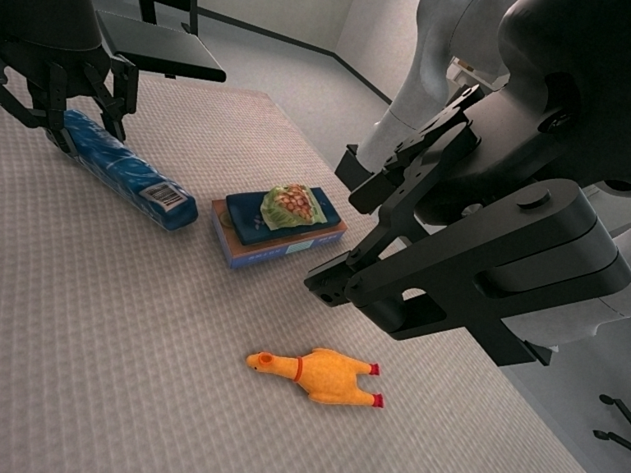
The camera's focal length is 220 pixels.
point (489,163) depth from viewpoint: 7 centimetres.
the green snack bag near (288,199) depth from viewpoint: 30 centimetres.
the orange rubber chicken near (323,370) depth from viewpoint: 22 centimetres.
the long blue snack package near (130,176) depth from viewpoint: 26 centimetres.
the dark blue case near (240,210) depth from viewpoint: 29 centimetres.
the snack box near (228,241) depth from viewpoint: 27 centimetres.
